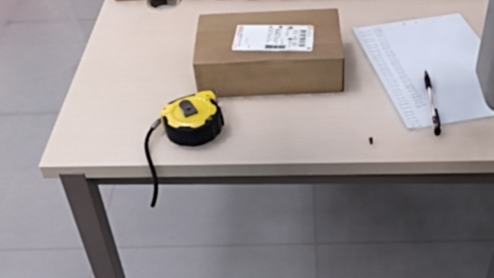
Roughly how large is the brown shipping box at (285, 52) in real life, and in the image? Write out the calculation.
Physical span ~ 24.0 cm
Edges: (192, 56), (342, 50)
Span in pixels = sqrt((342 - 192)**2 + (56 - 50)**2) = 150 px
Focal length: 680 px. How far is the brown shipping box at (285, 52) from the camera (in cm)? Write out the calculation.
Distance from the camera = focal length * physical span / span in pixels = 680 * 24.0 / 150 = 108.8 cm
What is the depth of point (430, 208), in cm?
193.2
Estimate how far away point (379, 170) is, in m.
1.02
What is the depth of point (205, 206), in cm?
197.2
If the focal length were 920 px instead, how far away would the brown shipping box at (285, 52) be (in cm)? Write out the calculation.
Distance from the camera = focal length * physical span / span in pixels = 920 * 24.0 / 150 = 147.2 cm
